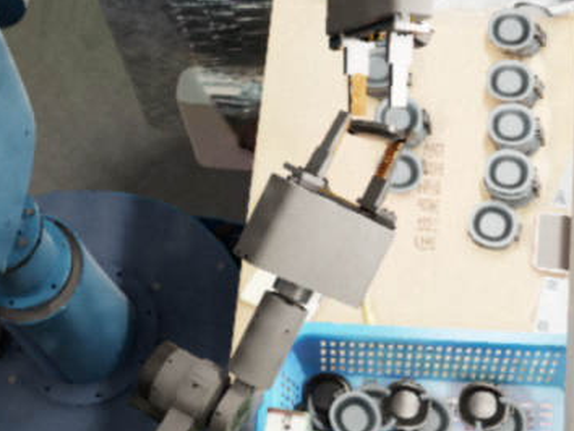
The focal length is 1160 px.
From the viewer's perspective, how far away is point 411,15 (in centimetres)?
103.3

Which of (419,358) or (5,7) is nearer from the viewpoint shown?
(5,7)

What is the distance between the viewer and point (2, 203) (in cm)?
122.3

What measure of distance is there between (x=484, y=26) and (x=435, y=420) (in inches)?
21.69

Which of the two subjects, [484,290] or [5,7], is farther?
[484,290]

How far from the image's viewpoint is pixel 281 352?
108.6 centimetres

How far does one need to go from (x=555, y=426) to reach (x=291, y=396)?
0.323 metres

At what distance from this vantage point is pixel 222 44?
1.991 m

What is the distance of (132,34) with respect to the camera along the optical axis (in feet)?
6.560

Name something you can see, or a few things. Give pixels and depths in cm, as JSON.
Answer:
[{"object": "blue plastic basket", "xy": [307, 360], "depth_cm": 141.3}, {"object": "round dish", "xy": [479, 402], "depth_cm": 141.5}]

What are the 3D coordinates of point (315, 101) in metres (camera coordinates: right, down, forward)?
(0.039, -0.156, 1.583)

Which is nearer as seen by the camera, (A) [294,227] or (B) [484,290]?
(A) [294,227]

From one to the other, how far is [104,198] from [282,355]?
1.024 m

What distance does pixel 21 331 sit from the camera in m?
1.634

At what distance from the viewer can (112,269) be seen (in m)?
1.994

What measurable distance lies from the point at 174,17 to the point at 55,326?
0.581 meters

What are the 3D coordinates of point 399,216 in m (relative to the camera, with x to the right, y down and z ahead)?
(0.147, 0.001, 1.520)

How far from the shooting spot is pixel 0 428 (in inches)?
75.62
